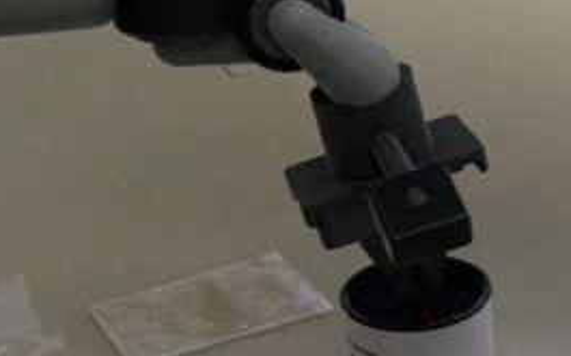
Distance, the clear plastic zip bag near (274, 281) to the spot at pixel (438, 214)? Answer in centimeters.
From the clear plastic zip bag near (274, 281) to the spot at pixel (438, 214) it is 36.8 cm.

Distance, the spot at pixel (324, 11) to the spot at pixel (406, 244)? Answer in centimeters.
From the spot at pixel (324, 11) to the spot at pixel (406, 244) it is 12.8 cm.

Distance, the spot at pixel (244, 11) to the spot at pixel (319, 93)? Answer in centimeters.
From the spot at pixel (244, 11) to the spot at pixel (319, 93) it is 7.4 cm.

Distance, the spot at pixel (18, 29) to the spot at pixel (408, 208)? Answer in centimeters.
From the spot at pixel (18, 29) to the spot at pixel (408, 208) it is 21.8 cm.

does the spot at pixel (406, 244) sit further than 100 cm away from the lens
No

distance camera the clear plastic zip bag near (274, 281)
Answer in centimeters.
The range from the camera to the clear plastic zip bag near (274, 281) is 114.0 cm.

